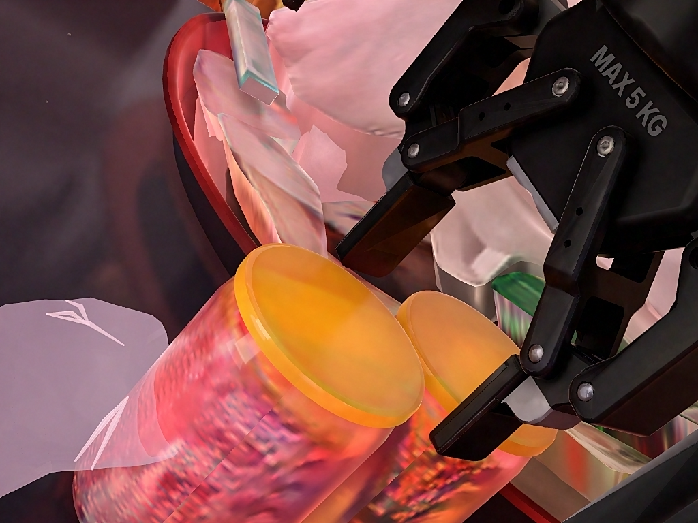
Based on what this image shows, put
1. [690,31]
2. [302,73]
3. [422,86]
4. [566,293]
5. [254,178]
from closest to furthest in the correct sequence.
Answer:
1. [690,31]
2. [566,293]
3. [422,86]
4. [254,178]
5. [302,73]

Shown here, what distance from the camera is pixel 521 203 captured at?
1.731 feet

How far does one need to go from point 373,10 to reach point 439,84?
0.256 metres

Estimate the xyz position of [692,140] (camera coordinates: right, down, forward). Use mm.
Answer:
(86, -30, 290)

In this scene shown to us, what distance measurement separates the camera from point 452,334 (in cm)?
38.0

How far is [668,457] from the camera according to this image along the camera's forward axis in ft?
0.285

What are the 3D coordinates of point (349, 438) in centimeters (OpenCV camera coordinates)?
(0.0, 4.9, 32.0)

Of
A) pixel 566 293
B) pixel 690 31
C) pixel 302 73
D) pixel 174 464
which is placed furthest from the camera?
pixel 302 73

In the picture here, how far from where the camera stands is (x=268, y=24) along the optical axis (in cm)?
64.4

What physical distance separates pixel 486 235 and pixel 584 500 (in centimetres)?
11.8

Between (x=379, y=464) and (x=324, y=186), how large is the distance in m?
0.211

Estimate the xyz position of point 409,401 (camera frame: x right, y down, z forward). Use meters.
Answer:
(0.017, 0.040, 0.331)

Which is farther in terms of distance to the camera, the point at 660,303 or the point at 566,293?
the point at 660,303

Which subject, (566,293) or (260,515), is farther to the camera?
(260,515)

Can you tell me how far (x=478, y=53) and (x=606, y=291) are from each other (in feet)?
0.333

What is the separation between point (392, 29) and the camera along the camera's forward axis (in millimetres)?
564

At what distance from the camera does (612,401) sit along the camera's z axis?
285 millimetres

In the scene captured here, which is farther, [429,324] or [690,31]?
[429,324]

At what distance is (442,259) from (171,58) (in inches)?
6.72

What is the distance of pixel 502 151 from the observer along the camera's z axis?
34.2 centimetres

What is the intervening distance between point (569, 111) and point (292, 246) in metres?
0.092

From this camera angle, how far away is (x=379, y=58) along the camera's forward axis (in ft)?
1.790

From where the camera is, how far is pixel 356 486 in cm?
37.0
